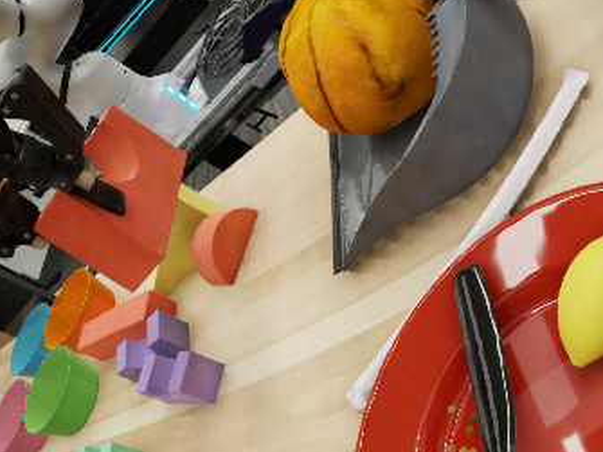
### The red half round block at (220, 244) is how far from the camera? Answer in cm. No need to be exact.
56 centimeters

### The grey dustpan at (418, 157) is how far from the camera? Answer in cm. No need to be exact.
38 centimeters

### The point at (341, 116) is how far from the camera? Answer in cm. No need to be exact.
45 centimeters

